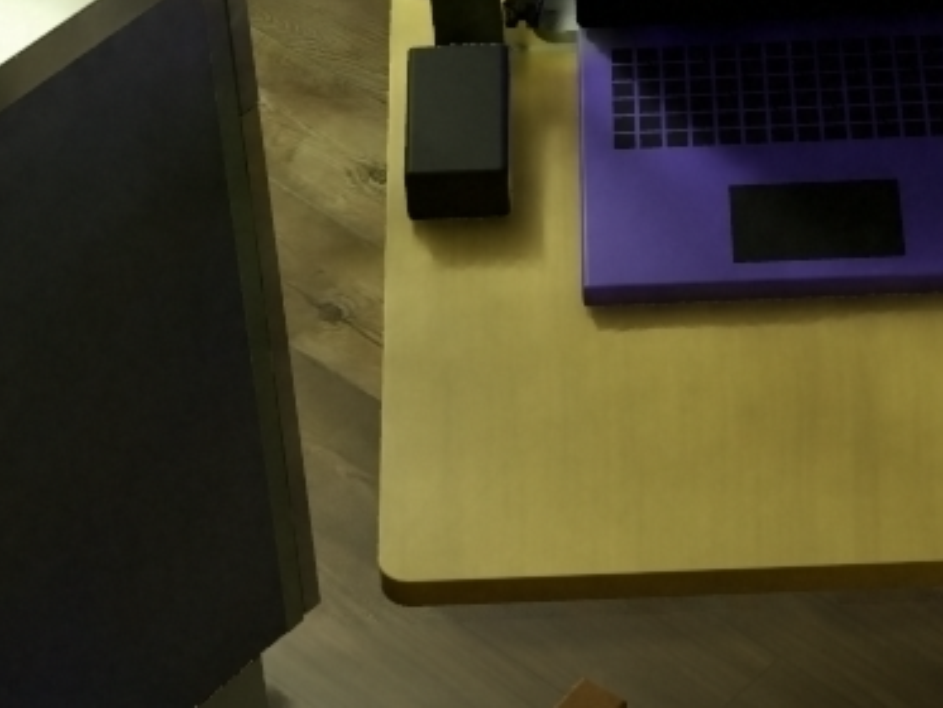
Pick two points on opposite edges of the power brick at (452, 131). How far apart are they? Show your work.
Real span ≈ 7.6 cm
Edges: (404, 131), (510, 131)
Span in the image = 510 - 404 = 106 px
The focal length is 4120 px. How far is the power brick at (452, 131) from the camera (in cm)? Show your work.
Distance from the camera = focal length × real span / span in the image = 4120 × 7.6 / 106 = 295.4 cm
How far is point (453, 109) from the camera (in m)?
3.00
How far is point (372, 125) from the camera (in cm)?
416.7
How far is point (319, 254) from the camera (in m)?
4.03
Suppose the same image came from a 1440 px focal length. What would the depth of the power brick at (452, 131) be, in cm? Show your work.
Distance from the camera = focal length × real span / span in the image = 1440 × 7.6 / 106 = 103.2 cm
